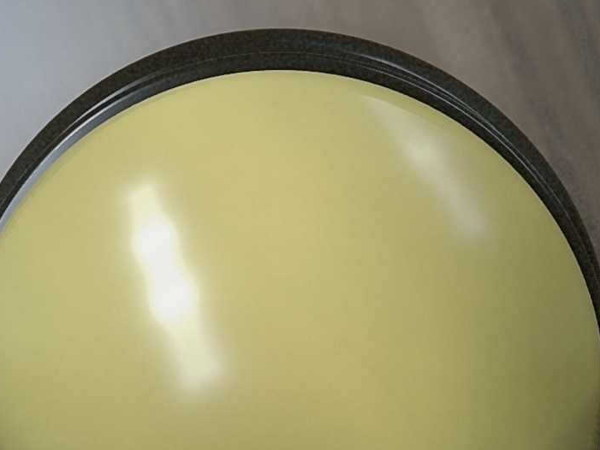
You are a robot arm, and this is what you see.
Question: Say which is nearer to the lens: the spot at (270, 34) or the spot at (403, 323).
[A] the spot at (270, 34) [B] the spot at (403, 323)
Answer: [B]

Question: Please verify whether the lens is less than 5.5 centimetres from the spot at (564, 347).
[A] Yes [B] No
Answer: [B]

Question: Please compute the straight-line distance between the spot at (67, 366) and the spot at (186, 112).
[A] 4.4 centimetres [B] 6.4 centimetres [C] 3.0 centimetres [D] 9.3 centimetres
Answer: [C]

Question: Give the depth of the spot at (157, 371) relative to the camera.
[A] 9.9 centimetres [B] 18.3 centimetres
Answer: [A]

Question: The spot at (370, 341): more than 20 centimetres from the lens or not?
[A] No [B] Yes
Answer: [A]

